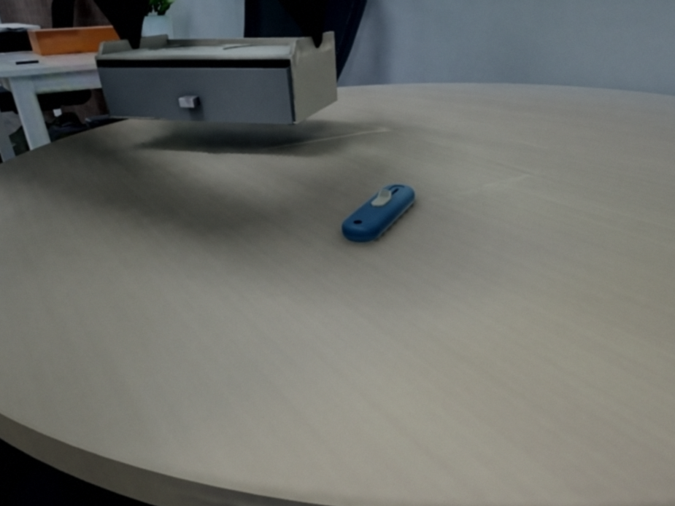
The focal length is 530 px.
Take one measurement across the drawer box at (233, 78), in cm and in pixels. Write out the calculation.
Physical span ≈ 27.5 cm
Endpoints: (100, 81), (336, 77)
Apparent span = sqrt((336 - 100)^2 + (81 - 77)^2) = 236 px
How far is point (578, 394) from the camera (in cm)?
24.0
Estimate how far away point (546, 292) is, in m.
0.321
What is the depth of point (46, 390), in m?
0.255
